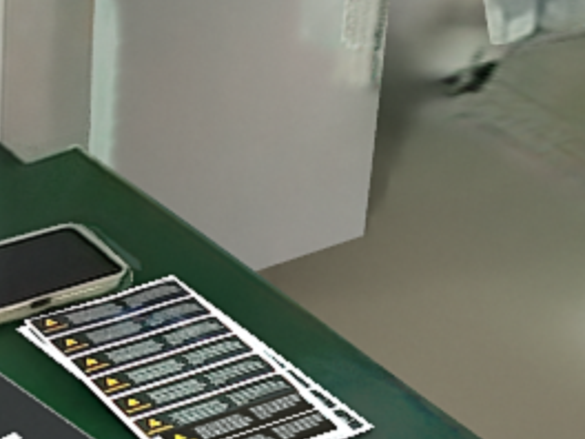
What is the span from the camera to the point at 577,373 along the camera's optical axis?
3.33 metres

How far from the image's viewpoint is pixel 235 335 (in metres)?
1.86

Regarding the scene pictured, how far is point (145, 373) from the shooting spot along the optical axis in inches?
71.46

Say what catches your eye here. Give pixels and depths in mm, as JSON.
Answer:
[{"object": "warning sticker sheets", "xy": [278, 413], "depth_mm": 1782}]

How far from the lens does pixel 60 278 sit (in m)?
1.90

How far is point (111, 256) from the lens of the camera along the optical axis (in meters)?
1.93

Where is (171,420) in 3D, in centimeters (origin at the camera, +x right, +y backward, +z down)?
(-7.9, -177.0, 13.2)

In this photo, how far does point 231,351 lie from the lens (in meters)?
1.85

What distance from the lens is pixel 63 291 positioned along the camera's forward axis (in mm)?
1885

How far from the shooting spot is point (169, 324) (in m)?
1.87
